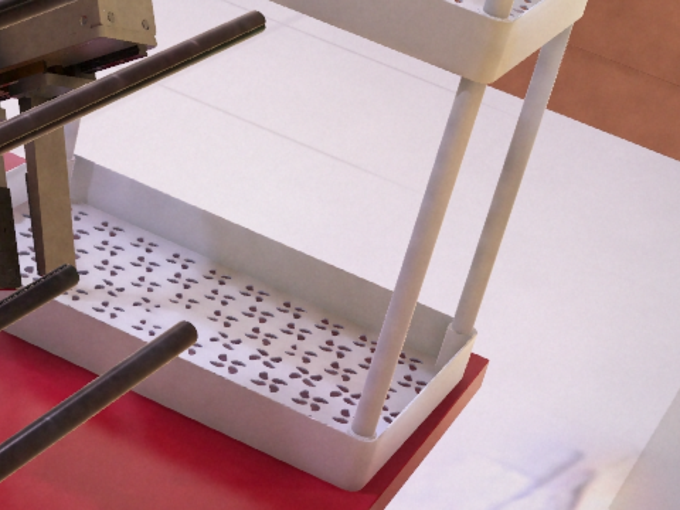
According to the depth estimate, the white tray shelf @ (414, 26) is 1.04 m from the camera.
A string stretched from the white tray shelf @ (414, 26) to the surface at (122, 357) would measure 0.30 m.
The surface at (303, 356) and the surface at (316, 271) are 0.09 m apart.
